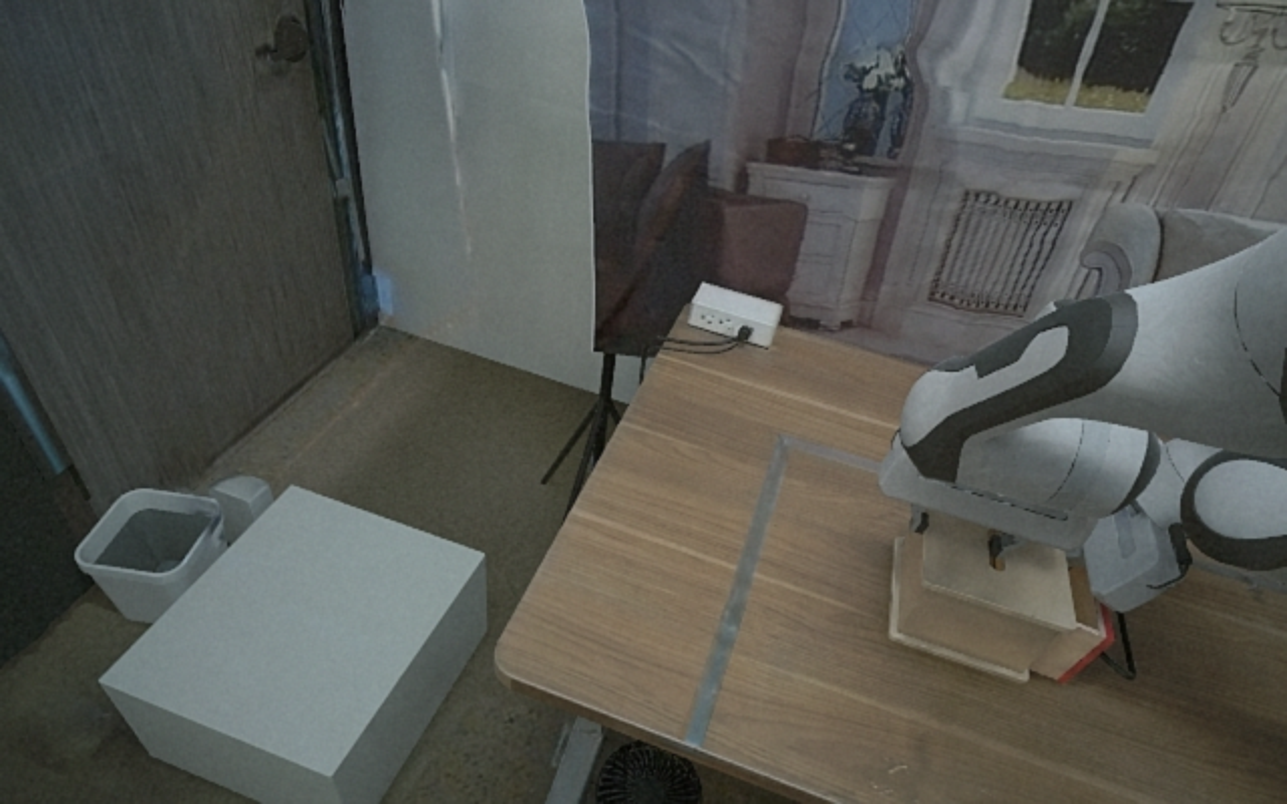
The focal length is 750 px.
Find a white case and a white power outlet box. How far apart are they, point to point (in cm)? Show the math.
White case: pixel (336, 612), depth ≈ 139.8 cm
White power outlet box: pixel (741, 312), depth ≈ 118.7 cm
Difference in the image plane ≈ 90.7 cm
Depth difference = 139.8 - 118.7 = 21.1 cm
Distance = √(difference in the image plane² + depth difference²) = √(90.7² + 21.1²) = 93.1 cm
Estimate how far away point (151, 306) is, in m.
1.62
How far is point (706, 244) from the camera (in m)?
1.22
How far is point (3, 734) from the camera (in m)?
1.43
